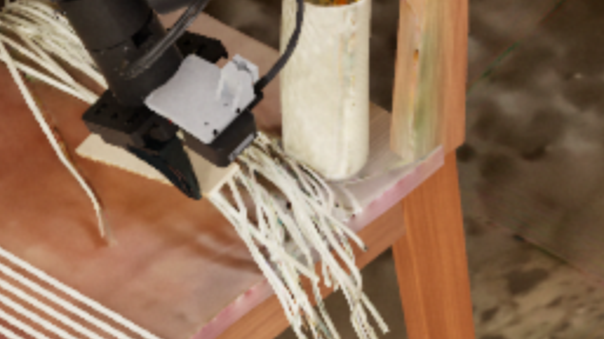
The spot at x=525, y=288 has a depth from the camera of 3.96 m.
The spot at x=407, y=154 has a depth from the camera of 3.41 m.
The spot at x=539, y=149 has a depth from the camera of 4.12 m.
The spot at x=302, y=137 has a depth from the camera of 3.39 m.
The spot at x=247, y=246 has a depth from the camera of 3.30 m.
